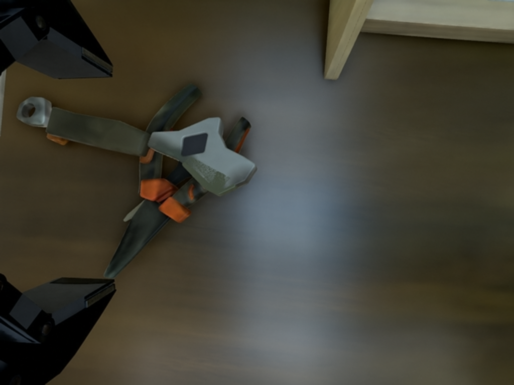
What translation, sideways and vertical only, points the jaws at the spot at x=362, y=23, in cm? Tell me briefly.
It needs 14.2 centimetres to the right and 10.4 centimetres up.
Along the approach direction, how far is the spot at x=467, y=0 past the fingertips, in cm? Tell me briefly.
Roughly 11.1 centimetres ahead of the tips.
Fingertips to the spot at x=362, y=16: how far, in cm? Tell me briefly.
It's 18.6 centimetres.
The spot at x=362, y=23 — depth, in cm? Tell me briefly.
20.4 centimetres.
Lining up with the spot at x=467, y=0 — what's the left/right and up/down move for the gripper, in cm? Tell me briefly.
I'd say 23.1 centimetres to the right and 14.1 centimetres up.
